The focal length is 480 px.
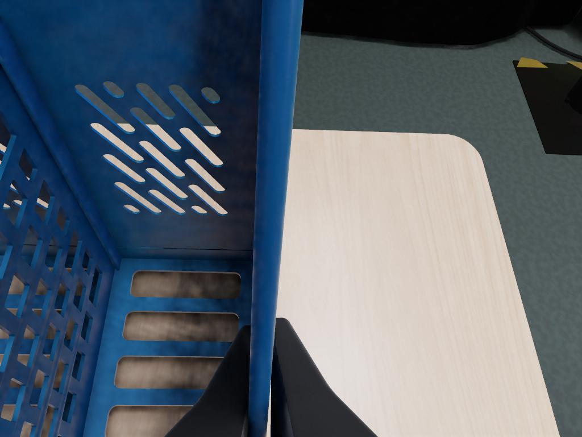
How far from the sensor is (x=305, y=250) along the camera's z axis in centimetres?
29.4

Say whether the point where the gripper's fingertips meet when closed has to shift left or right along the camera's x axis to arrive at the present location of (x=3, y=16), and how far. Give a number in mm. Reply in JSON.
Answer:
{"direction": "left", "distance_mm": 77}

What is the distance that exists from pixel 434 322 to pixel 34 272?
206 mm

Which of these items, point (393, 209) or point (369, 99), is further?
point (369, 99)

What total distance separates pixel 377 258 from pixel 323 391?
223 mm

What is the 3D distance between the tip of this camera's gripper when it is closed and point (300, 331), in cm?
15.7

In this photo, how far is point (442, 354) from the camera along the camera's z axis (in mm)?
266

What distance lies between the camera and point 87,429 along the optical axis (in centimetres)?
22.7

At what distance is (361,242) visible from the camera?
299 millimetres

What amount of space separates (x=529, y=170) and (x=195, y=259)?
110.7 centimetres

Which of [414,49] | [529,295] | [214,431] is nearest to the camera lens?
[214,431]

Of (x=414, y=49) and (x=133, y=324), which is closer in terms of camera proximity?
(x=133, y=324)

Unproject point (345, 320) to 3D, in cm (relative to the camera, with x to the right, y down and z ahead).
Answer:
(3.1, 5.8, 27.2)

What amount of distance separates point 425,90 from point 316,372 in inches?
51.73

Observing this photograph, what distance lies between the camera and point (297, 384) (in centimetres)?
7.8

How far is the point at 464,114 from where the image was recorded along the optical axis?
1255 millimetres

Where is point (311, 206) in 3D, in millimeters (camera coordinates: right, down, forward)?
(13, -8, 311)

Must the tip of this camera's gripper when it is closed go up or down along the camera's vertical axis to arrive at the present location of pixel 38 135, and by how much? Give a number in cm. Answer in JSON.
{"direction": "up", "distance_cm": 5.9}

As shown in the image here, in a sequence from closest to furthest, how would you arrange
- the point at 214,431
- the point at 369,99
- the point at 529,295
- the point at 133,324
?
the point at 214,431 < the point at 133,324 < the point at 529,295 < the point at 369,99

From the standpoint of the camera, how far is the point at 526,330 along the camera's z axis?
0.276 m

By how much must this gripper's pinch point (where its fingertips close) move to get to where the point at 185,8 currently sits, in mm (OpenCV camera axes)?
(-24, -89, 23)

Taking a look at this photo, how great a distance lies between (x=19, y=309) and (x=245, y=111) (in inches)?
4.07

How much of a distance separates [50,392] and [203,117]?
1.058 m

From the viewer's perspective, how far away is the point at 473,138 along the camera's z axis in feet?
3.981

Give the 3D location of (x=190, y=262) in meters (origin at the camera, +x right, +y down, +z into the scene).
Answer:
(-0.058, 0.025, 0.275)

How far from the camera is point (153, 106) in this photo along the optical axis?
0.172 meters

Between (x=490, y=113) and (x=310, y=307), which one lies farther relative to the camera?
(x=490, y=113)
